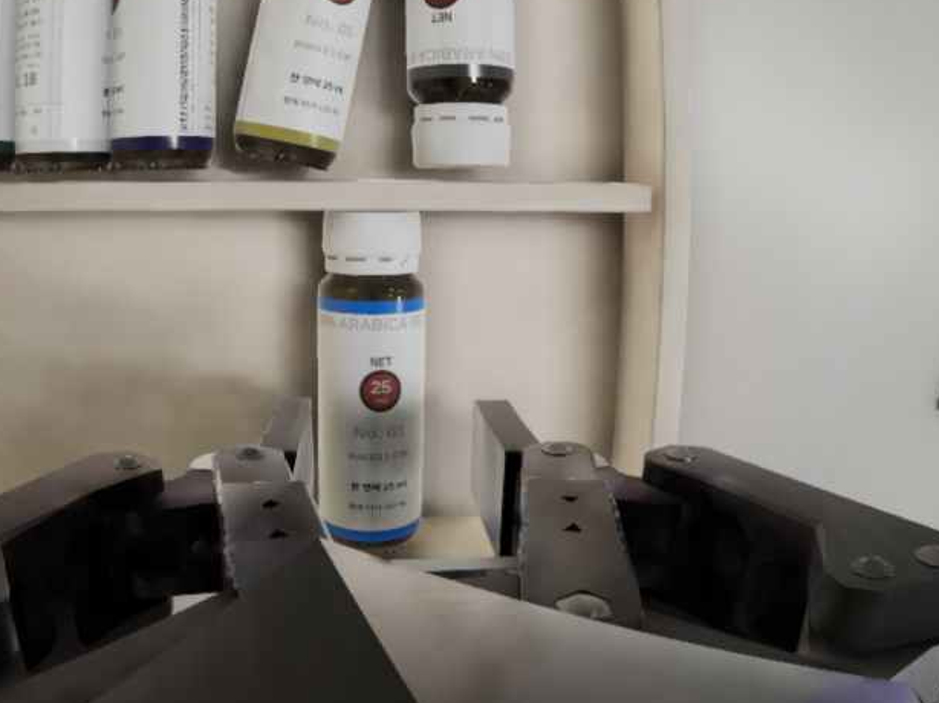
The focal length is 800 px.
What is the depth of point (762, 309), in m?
0.196
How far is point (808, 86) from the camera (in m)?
0.191
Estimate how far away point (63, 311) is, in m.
0.193
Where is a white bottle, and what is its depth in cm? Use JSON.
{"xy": [357, 396], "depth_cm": 17.0}
